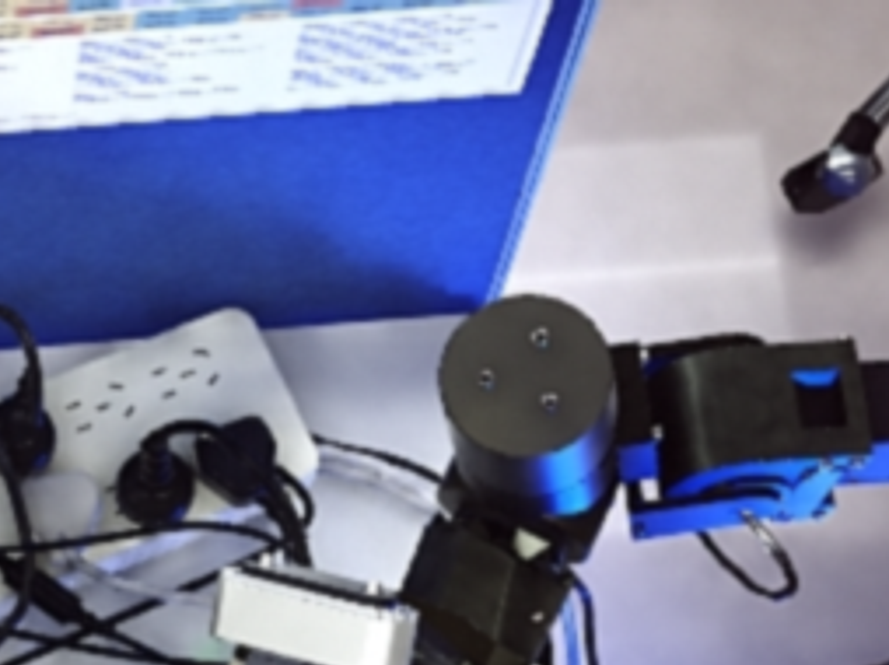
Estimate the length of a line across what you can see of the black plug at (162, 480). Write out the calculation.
Physical size ≈ 3.8 cm
Opposite edges: (126, 518), (185, 458)
Size in pixels = √((185 - 126)² + (518 - 458)²) = 84 px
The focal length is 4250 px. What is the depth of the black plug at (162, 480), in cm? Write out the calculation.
Distance from the camera = focal length · physical size / size in pixels = 4250 · 3.8 / 84 = 192.3 cm
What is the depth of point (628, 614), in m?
2.741
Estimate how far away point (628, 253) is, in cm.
281.9
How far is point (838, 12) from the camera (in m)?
2.878
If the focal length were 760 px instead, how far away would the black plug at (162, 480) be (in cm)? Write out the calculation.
Distance from the camera = focal length · physical size / size in pixels = 760 · 3.8 / 84 = 34.4 cm
